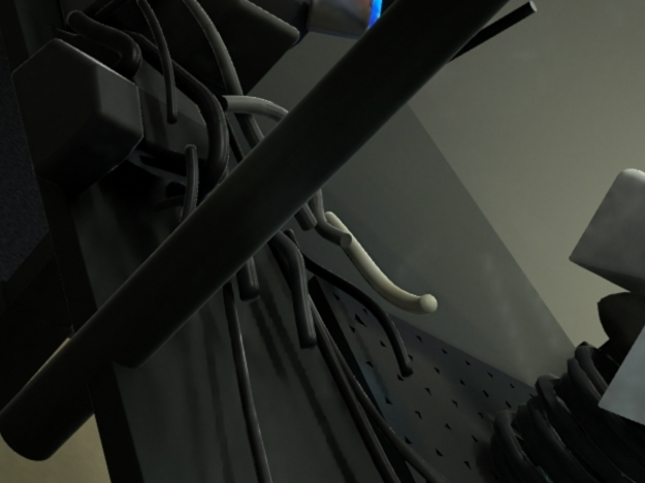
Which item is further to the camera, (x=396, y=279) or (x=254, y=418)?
(x=396, y=279)

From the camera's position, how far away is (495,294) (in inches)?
35.02

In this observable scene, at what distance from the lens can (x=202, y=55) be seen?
55.1cm

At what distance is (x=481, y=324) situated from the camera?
792 millimetres

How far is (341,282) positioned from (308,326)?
0.09 meters

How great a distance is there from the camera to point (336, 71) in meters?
0.36

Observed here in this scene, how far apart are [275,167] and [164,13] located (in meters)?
0.25

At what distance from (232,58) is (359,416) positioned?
208mm

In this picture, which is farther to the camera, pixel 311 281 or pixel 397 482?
pixel 311 281

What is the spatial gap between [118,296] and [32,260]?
0.67 metres

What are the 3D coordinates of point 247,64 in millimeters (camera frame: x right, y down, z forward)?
(-40, -94, 565)

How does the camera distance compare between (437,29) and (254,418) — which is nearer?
(437,29)

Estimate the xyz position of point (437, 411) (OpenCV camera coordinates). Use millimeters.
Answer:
(61, 91, 562)

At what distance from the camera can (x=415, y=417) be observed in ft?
1.75

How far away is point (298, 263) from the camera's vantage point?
50.3cm

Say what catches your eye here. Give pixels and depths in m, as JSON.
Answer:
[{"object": "dark grey angular block", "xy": [74, 121], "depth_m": 0.441}]

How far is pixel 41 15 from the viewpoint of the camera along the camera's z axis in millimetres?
593

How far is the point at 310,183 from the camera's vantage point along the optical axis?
1.201 ft
